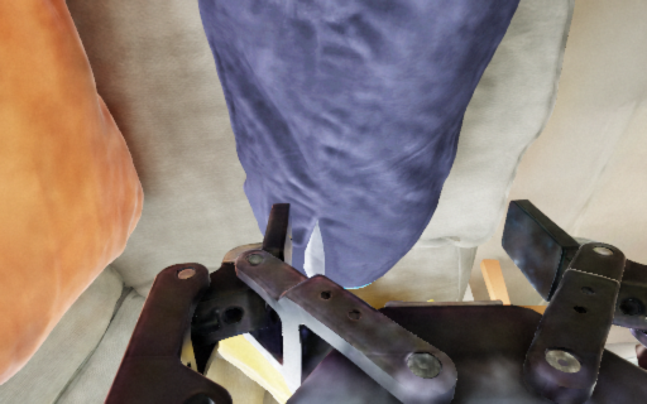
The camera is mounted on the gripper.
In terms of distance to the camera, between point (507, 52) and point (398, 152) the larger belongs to point (507, 52).
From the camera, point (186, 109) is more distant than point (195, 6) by 7 cm.
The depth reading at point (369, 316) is 9 cm.
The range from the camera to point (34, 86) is 24 cm.
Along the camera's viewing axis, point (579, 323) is 8 cm out.
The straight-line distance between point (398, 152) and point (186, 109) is 22 cm.
